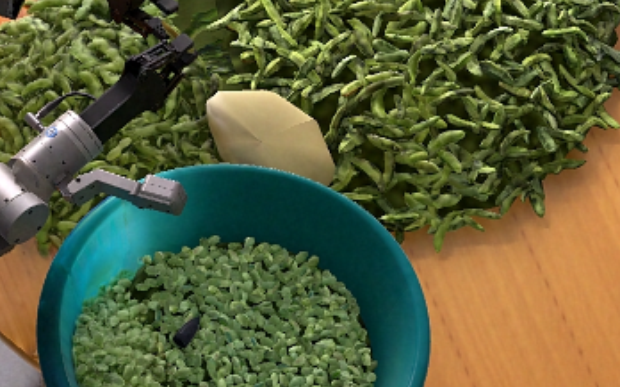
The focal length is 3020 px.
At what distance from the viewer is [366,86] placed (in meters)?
3.429

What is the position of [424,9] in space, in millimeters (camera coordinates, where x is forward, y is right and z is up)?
(3477, 133, 212)

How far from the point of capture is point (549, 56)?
3.495 meters

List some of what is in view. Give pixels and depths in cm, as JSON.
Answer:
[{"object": "teal basin", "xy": [305, 280], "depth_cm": 332.1}]

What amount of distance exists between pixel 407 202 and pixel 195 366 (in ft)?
1.075

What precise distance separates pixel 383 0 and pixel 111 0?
0.332m

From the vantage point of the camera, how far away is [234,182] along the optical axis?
3.310m

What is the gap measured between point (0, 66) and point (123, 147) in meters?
0.203

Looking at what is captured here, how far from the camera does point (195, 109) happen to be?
3427 mm

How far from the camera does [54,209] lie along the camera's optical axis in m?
3.403

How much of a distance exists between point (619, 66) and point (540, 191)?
0.191 m

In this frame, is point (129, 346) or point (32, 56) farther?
point (32, 56)

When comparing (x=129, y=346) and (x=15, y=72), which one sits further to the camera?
(x=15, y=72)

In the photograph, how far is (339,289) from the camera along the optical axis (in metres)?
3.323

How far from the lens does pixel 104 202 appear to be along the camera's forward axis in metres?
3.280

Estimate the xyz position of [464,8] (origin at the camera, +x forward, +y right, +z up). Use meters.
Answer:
(3.470, 0.177, 0.213)

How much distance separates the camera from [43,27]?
351.0cm
